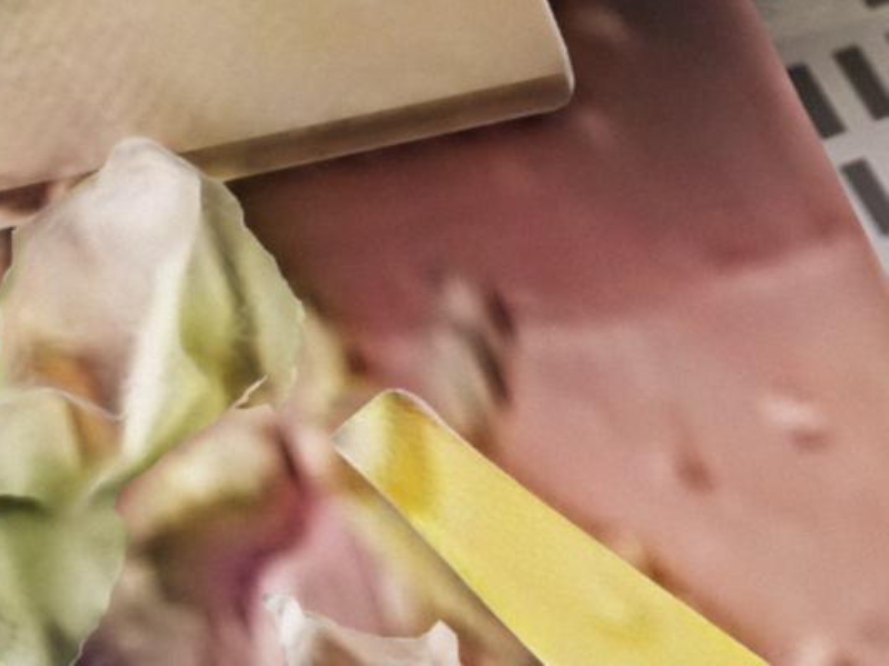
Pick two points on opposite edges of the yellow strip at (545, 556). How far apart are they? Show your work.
Physical size: about 2.0 cm
Endpoints: (498, 619), (572, 522)
Size in pixels = sqrt((572 - 498)^2 + (619 - 522)^2) = 122 px
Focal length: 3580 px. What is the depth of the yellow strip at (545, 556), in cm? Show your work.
Distance from the camera = focal length * physical size / size in pixels = 3580 * 2.0 / 122 = 58.7 cm
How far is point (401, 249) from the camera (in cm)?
63.8
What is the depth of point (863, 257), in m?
0.64
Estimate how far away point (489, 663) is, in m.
0.60
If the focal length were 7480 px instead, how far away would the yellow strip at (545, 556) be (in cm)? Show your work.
Distance from the camera = focal length * physical size / size in pixels = 7480 * 2.0 / 122 = 122.6 cm
